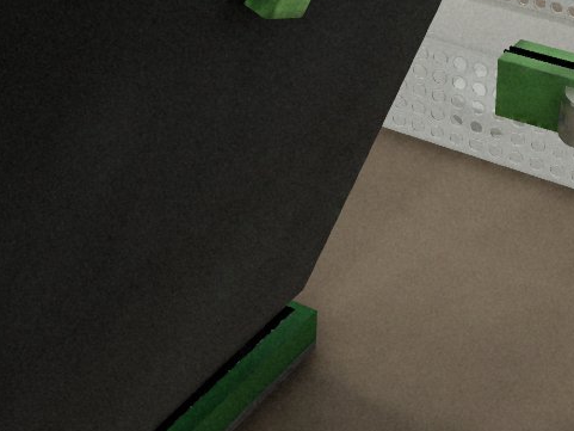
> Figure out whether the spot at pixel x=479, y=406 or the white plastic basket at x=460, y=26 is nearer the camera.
the spot at pixel x=479, y=406
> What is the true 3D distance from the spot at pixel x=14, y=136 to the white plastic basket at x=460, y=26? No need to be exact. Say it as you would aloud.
sixty-seven centimetres
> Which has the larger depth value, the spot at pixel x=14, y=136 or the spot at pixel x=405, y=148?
the spot at pixel x=405, y=148
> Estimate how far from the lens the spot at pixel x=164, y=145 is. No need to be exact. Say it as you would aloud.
thirty-three centimetres
